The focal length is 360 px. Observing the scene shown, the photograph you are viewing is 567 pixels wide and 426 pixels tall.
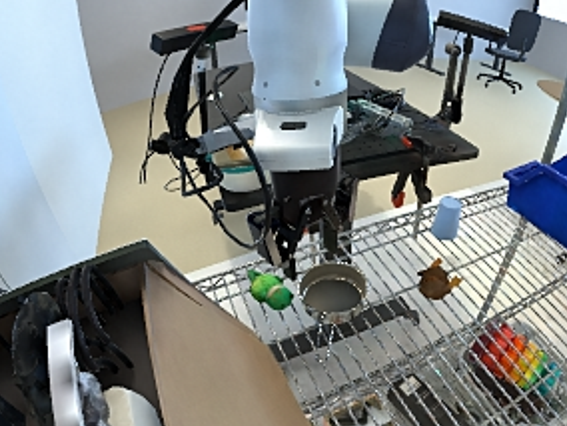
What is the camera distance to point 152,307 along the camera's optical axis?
26.0cm

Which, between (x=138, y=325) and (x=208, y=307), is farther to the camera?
(x=208, y=307)

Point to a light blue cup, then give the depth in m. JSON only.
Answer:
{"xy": [440, 231], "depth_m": 0.561}

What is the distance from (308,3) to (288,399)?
37.8 cm

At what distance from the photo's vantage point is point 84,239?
1.69 metres

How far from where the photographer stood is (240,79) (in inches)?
54.35

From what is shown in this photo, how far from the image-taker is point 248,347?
0.37 metres

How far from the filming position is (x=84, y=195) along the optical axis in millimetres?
1873

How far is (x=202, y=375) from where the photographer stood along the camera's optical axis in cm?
24.9

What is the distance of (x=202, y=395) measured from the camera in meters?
0.23

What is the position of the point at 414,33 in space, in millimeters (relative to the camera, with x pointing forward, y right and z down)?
(305, 117, -181)

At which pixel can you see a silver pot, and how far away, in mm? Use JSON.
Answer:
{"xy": [326, 301], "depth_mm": 489}

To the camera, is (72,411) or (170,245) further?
(170,245)

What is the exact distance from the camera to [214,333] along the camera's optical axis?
0.32 meters

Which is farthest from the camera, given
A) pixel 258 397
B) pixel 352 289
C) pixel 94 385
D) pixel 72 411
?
pixel 352 289

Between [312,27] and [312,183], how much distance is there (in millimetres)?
147

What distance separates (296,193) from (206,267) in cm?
134.6

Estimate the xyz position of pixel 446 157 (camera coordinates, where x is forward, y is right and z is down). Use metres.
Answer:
(0.731, 0.355, -0.133)

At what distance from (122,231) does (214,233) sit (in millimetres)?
594
